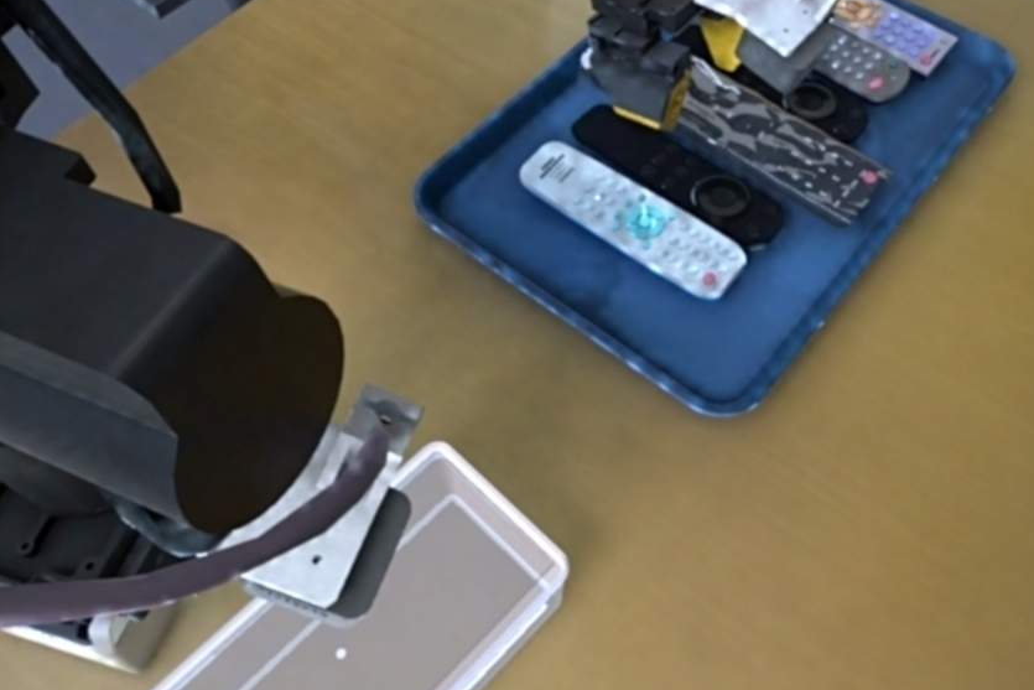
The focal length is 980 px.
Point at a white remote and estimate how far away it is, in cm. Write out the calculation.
Position in the image: (606, 195)
Opposite edges: (531, 158), (734, 280)
Size in pixels = √((734 - 531)² + (280 - 158)²) = 237 px
Physical size ≈ 15.4 cm
Distance = focal length · physical size / size in pixels = 980 · 15.4 / 237 = 63.7 cm
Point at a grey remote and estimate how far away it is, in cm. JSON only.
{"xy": [868, 72], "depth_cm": 67.8}
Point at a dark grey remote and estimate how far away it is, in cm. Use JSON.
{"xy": [789, 154], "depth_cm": 62.5}
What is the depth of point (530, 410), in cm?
54.9
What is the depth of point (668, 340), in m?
0.574
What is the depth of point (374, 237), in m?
0.618
